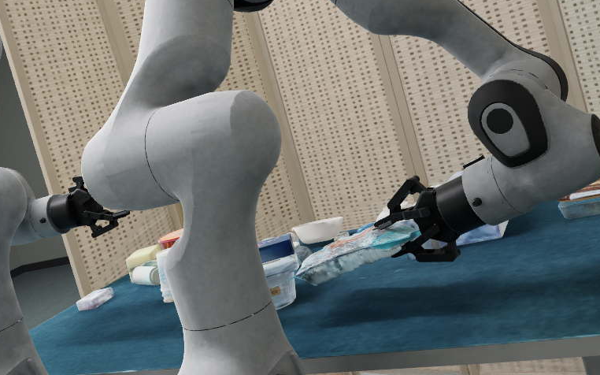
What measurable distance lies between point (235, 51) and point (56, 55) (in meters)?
0.652

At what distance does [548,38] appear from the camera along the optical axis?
80.43 inches

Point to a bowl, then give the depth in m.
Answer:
[305, 232], 1.712 m

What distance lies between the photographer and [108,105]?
7.503 feet

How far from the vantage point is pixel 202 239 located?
80.0cm

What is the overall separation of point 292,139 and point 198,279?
1832 millimetres

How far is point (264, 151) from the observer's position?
0.774 m

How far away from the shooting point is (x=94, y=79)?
7.390 ft

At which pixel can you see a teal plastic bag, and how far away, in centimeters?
(375,248), 110.3 centimeters

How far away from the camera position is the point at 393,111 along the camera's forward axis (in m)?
2.317

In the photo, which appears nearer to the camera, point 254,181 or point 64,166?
point 254,181

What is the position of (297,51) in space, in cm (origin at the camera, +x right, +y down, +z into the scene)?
(-1.0, -45.2, 250.0)

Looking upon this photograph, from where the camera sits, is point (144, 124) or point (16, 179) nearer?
point (144, 124)

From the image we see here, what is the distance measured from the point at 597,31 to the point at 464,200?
43.03 inches

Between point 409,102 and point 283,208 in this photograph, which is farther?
point 283,208

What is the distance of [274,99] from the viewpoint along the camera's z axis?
2615 millimetres

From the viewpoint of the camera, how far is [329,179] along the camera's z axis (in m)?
2.573

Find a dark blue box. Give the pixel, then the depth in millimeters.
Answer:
(276, 247), 1368 millimeters

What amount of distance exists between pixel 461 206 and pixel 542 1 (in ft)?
3.904

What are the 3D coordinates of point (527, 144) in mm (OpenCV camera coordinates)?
(276, -52, 943)
